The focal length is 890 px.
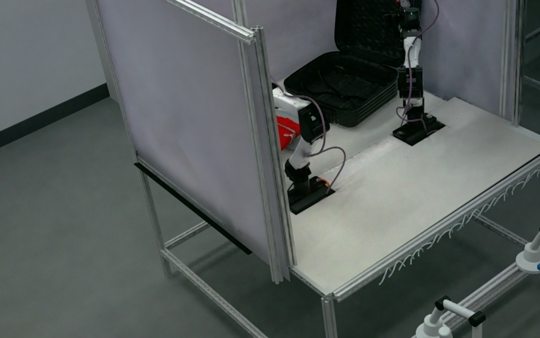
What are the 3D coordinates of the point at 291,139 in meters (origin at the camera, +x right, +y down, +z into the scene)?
(0.089, -0.122, 3.665)

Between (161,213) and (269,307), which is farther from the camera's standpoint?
(161,213)

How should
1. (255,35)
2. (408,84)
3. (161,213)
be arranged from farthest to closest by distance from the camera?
1. (161,213)
2. (408,84)
3. (255,35)

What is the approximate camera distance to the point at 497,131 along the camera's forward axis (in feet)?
11.96

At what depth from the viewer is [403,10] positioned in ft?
12.88

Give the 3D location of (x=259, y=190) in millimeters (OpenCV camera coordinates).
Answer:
(-36, 71, 2999)

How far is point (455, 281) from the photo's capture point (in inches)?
160.77

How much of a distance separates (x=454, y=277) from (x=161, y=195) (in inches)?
66.78

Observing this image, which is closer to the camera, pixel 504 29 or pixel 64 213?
pixel 504 29

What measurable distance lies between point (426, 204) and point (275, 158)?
2.477 ft

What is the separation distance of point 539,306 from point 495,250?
1.338 feet

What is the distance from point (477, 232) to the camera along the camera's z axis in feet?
14.23

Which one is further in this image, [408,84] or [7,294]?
[7,294]

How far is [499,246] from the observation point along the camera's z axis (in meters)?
4.24

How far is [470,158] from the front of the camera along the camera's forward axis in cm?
351.9

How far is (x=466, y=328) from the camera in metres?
3.85

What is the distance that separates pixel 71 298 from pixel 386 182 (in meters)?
1.75

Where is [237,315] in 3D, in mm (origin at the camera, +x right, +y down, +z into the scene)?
(-140, 628, 3819)

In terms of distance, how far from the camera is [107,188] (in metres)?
5.01

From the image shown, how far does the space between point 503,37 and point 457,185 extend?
0.64 meters

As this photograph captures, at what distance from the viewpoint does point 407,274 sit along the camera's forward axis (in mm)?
4157

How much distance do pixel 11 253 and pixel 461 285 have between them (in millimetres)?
2306

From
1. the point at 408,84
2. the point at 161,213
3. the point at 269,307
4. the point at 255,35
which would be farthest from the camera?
the point at 161,213
